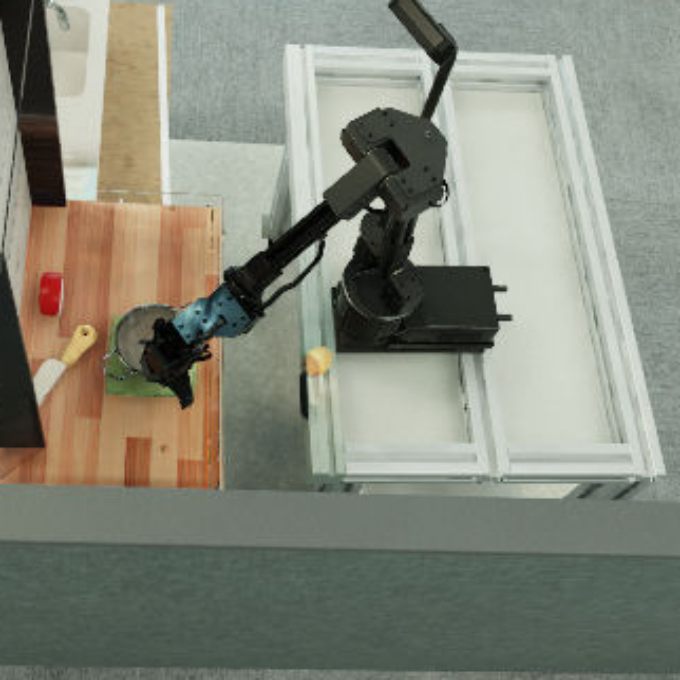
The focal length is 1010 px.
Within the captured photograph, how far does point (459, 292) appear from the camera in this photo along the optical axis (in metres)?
1.258

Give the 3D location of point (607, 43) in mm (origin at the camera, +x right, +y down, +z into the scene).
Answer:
(596, -672, 2351)

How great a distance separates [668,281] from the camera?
2.085m

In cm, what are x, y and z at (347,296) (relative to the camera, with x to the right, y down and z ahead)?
(0.6, -5.1, 119.4)

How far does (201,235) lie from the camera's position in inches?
51.24

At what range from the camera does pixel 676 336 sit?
2.030m

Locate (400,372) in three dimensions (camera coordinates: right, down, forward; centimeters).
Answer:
(7.5, 4.2, 132.2)

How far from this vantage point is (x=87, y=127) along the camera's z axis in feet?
4.411

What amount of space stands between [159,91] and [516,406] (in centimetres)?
71.9

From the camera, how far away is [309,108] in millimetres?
1438

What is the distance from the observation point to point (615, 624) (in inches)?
51.83

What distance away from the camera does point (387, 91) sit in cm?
152.6

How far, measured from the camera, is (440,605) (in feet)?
3.897
